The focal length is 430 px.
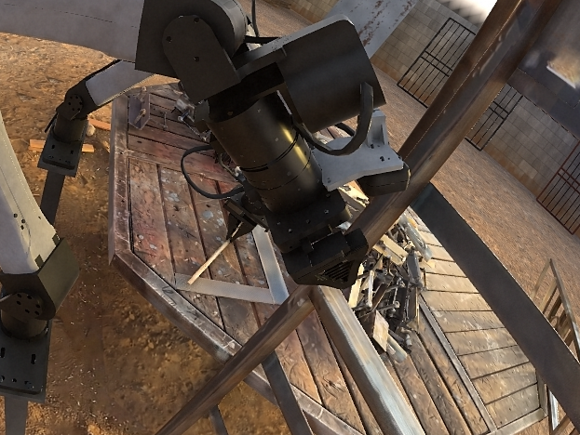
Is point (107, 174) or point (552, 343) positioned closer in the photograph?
point (552, 343)

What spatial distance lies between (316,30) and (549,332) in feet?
1.060

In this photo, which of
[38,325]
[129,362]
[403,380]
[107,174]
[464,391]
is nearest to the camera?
[38,325]

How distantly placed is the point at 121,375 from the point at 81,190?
0.875m

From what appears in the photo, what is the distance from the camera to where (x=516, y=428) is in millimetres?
846

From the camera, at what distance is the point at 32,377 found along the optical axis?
0.421m

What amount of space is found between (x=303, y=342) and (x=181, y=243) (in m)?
0.290

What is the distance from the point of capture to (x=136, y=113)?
40.37 inches

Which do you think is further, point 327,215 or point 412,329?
point 412,329

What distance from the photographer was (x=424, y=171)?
0.435 meters

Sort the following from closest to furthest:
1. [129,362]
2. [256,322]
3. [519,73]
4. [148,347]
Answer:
[519,73] < [256,322] < [129,362] < [148,347]

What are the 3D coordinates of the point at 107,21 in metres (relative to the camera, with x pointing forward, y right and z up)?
(0.242, -0.120, 0.129)

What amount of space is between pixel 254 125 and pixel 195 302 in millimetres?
469

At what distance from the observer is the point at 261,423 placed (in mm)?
1356

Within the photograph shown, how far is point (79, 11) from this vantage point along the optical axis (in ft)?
0.791

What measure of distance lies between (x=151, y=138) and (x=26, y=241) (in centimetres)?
67.6

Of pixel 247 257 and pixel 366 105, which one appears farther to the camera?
pixel 247 257

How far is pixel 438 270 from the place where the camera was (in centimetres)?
126.1

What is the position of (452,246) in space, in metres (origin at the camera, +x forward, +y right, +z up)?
(0.420, 0.169, -0.032)

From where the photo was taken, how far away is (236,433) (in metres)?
1.277

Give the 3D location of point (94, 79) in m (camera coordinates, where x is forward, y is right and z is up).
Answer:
(0.690, -0.356, 0.249)

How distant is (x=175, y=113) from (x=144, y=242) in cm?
56.1

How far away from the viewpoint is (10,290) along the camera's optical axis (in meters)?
0.387
